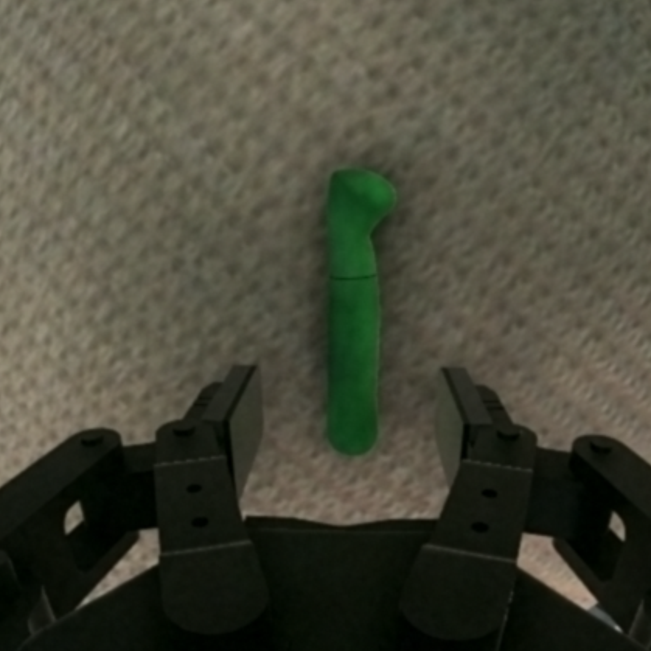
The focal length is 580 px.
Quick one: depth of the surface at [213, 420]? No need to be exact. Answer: 0.12 metres
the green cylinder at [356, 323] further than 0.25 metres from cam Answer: No
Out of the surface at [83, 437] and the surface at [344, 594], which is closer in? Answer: The surface at [344, 594]
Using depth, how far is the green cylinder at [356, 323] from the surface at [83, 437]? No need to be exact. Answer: 0.08 metres
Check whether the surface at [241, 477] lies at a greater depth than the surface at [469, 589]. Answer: Yes
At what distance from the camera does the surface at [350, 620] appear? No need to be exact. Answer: 0.07 metres
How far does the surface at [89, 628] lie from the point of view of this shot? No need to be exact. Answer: 0.06 metres
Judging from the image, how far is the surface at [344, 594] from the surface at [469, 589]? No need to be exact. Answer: 0.02 metres
